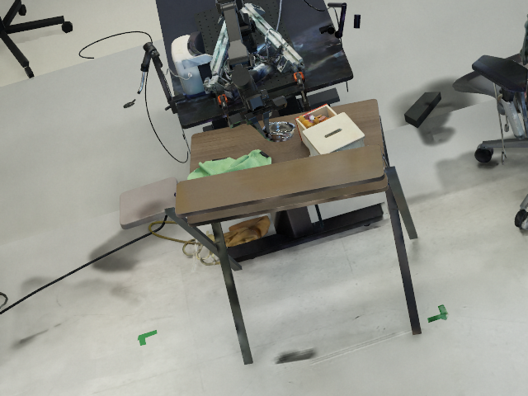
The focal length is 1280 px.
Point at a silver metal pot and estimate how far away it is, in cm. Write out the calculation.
Location: (277, 130)
Endpoints: (264, 132), (293, 132)
Span in pixels = 293 - 264 = 29 px
Real span ~ 9.0 cm
Depth = focal length * real span / span in pixels = 1280 * 9.0 / 29 = 397.2 cm
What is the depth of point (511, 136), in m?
4.983
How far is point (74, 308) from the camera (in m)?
4.805
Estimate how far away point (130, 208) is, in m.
5.127
